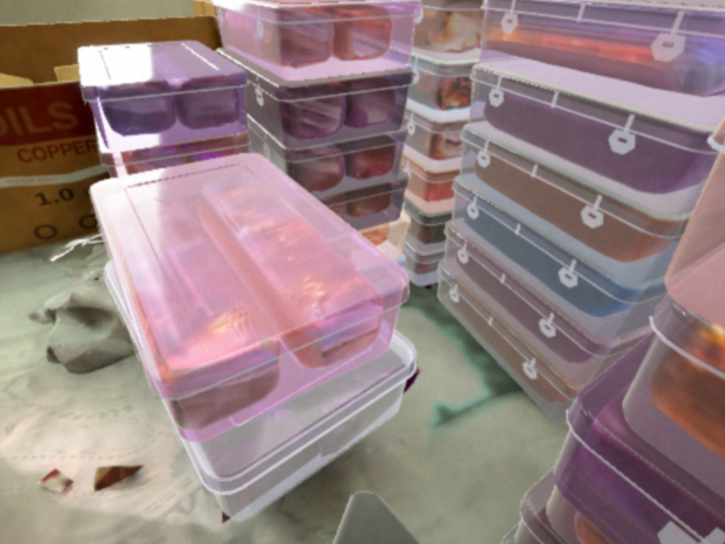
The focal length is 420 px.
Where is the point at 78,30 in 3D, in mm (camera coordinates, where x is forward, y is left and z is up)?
(648, 472, 399)

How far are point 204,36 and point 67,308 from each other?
0.65 meters

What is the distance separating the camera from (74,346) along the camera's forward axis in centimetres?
30.2

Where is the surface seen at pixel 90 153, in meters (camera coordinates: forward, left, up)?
(0.391, 0.269, 0.117)

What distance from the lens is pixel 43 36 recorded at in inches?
24.66

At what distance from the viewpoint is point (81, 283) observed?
35.1cm

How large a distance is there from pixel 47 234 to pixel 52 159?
99mm

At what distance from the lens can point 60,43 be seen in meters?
0.64

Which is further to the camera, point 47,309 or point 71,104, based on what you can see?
point 71,104

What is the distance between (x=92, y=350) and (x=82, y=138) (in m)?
0.21

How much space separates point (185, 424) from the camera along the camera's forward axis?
5.38 inches

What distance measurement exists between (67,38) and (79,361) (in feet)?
2.06

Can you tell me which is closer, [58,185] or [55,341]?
[55,341]

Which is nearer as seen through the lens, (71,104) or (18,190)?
(71,104)

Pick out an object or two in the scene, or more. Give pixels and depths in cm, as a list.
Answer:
- translucent plastic box (288, 442): 15.2 cm
- thin white scrap (59, 254): 43.3 cm

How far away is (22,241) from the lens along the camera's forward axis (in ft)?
1.39

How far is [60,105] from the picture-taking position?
35.0cm

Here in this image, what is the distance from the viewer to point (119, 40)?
68.5 centimetres
